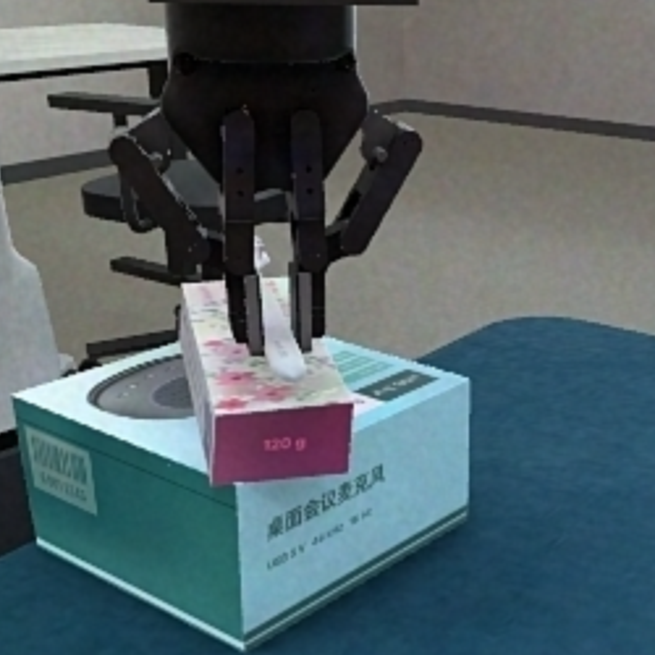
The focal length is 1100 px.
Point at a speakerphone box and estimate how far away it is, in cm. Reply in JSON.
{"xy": [124, 446], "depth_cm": 51.8}
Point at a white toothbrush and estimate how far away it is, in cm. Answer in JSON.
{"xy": [292, 360], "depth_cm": 46.8}
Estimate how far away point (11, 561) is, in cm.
58.7
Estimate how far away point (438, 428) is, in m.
0.59
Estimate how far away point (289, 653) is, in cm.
51.8
